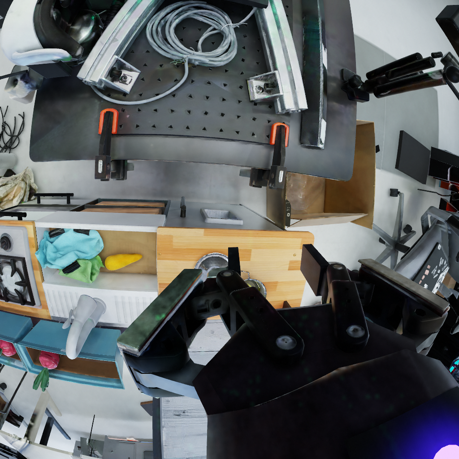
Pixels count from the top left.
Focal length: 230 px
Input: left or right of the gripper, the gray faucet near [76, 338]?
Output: left
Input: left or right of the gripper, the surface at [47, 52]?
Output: left
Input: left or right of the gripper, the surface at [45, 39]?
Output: left
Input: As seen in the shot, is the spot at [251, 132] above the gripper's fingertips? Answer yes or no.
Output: yes
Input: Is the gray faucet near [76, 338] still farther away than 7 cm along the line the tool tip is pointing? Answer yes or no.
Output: yes
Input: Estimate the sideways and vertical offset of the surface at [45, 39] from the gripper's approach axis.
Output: left 23.9 cm and up 23.2 cm
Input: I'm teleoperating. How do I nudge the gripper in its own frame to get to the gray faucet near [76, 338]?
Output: left 28.9 cm, down 20.4 cm and forward 9.0 cm
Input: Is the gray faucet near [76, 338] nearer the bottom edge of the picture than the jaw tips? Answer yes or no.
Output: yes
